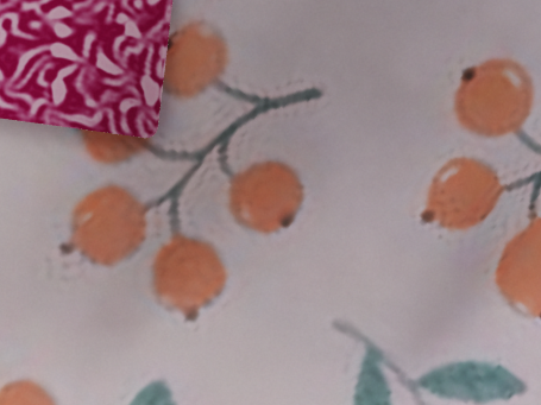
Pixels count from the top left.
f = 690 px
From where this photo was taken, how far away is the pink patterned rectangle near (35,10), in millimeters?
Maybe 191 millimeters.
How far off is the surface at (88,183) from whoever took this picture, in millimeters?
Somewhere near 195 millimeters.
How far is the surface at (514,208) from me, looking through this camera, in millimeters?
The camera is 202 millimeters from the surface at (514,208).
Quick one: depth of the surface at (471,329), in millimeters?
The depth is 202 millimeters.
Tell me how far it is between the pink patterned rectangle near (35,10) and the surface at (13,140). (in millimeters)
That's roughly 35 millimeters.
